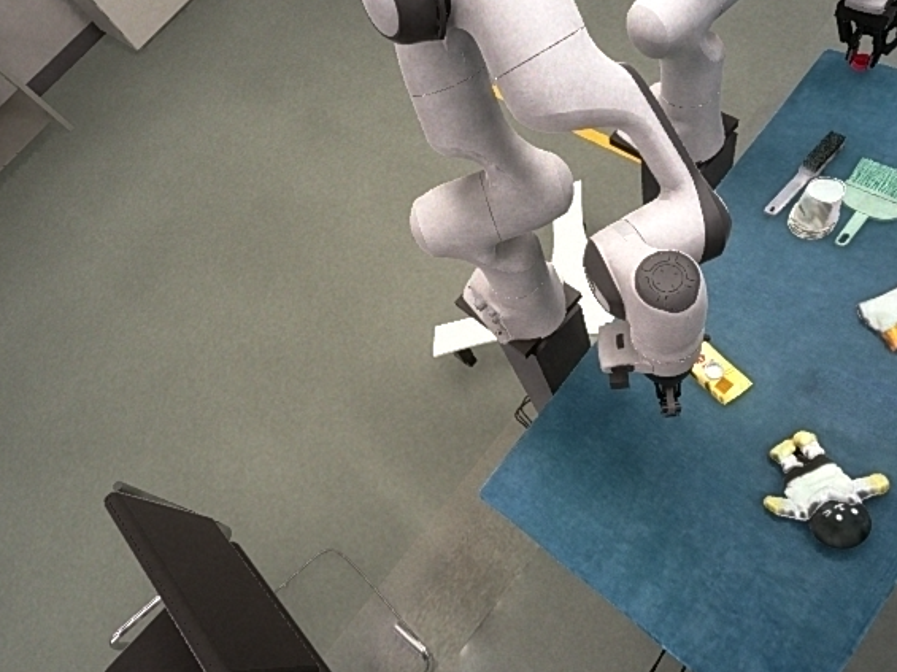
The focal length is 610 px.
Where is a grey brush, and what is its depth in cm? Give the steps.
Pixel: (821, 153)
Opposite edges: (768, 215), (841, 133)
Size in pixels = sqrt((841 - 768)^2 + (215 - 133)^2) = 110 px
True size ≈ 21.0 cm
Depth = focal length * true size / size in pixels = 610 * 21.0 / 110 = 116.5 cm
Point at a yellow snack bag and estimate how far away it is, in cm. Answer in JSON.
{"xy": [726, 393], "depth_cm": 106.1}
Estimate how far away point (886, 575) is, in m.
0.911
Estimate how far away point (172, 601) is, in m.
1.029
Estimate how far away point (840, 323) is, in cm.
107.2
